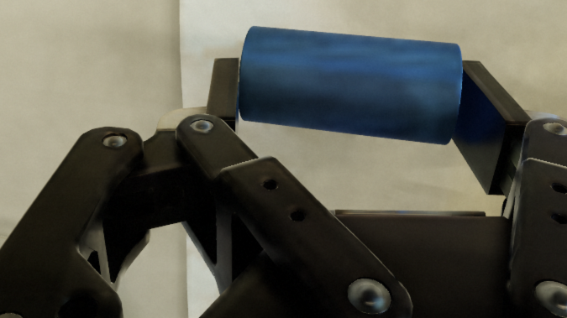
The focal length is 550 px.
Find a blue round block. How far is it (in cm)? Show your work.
Pixel: (374, 73)
Opposite edges: (345, 133), (354, 34)
Span in pixels = sqrt((354 - 345)^2 + (133 - 34)^2) = 99 px
Physical span: about 2.8 cm
Depth = focal length * physical span / span in pixels = 550 * 2.8 / 99 = 15.6 cm
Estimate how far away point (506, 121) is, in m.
0.128
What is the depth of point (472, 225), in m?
0.096
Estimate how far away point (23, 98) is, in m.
0.259
